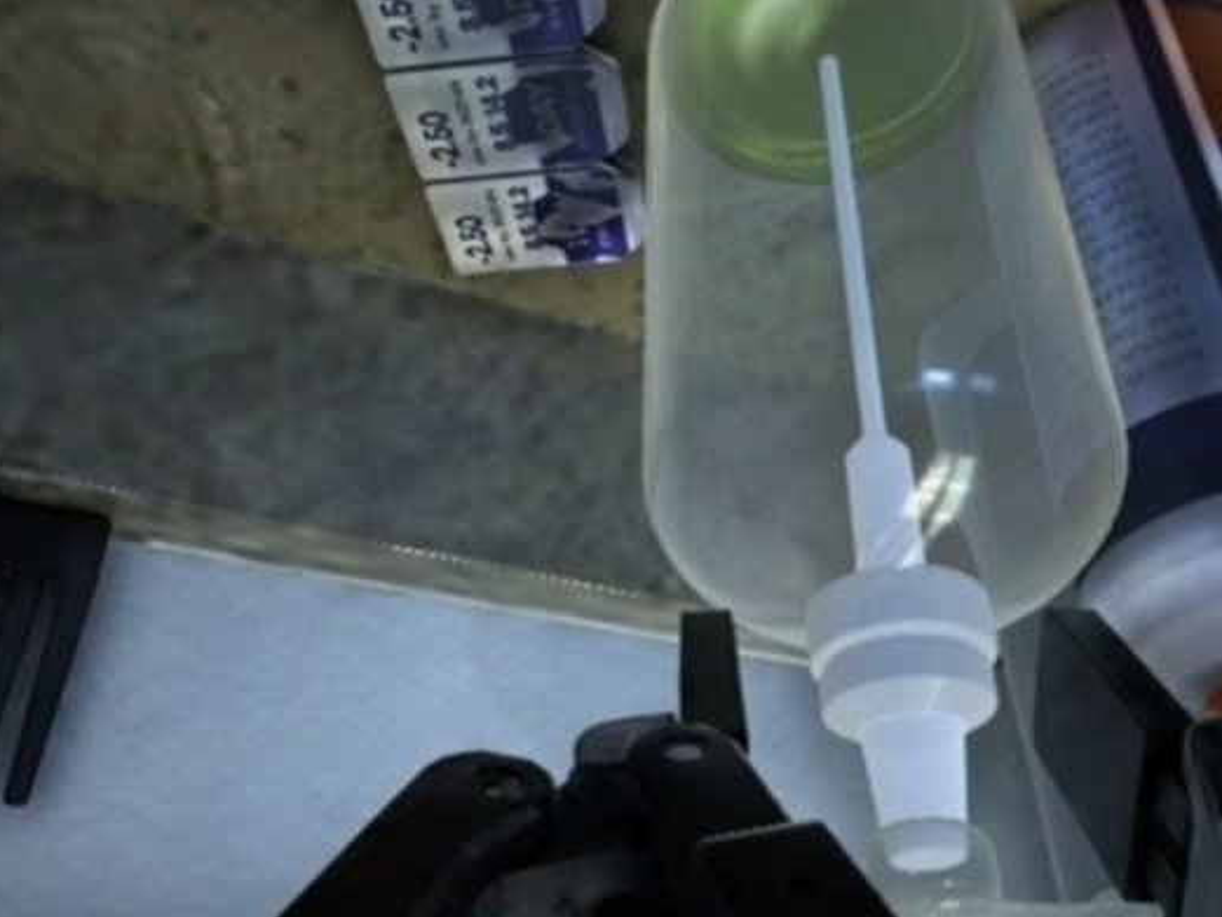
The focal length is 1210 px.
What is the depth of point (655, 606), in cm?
29.1
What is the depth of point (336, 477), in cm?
26.8
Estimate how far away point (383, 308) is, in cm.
29.9
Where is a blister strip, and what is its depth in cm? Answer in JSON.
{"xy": [517, 139], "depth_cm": 25.6}
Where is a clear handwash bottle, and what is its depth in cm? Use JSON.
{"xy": [782, 249], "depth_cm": 17.1}
